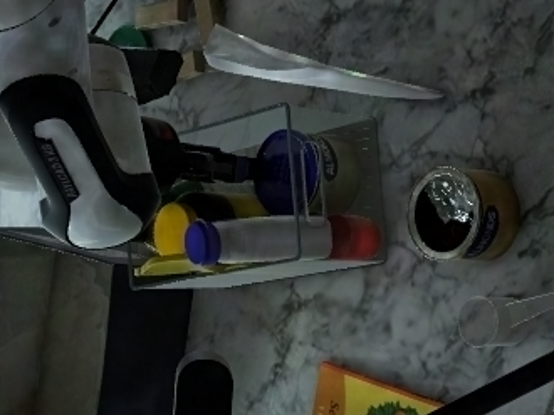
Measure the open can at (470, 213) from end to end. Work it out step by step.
Real size ≈ 10.4 cm
Edge pixels: (406, 211), (520, 216)
Size in the image = √((520 − 406)² + (216 − 211)²) = 114 px
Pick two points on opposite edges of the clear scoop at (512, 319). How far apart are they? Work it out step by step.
Real size ≈ 4.2 cm
Edge pixels: (512, 297), (514, 344)
Size in the image = √((514 − 512)² + (344 − 297)²) = 47 px
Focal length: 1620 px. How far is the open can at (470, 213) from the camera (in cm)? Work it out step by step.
Distance from the camera = focal length × real size ÷ size in the image = 1620 × 10.4 ÷ 114 = 147.8 cm
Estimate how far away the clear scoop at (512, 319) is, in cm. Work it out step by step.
Distance from the camera = focal length × real size ÷ size in the image = 1620 × 4.2 ÷ 47 = 144.8 cm
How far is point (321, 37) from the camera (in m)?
1.660
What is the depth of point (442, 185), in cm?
146.2
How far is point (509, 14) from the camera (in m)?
1.484
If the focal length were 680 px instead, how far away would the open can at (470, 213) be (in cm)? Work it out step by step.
Distance from the camera = focal length × real size ÷ size in the image = 680 × 10.4 ÷ 114 = 62.0 cm
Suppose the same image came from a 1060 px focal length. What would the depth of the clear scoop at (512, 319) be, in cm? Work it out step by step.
Distance from the camera = focal length × real size ÷ size in the image = 1060 × 4.2 ÷ 47 = 94.7 cm
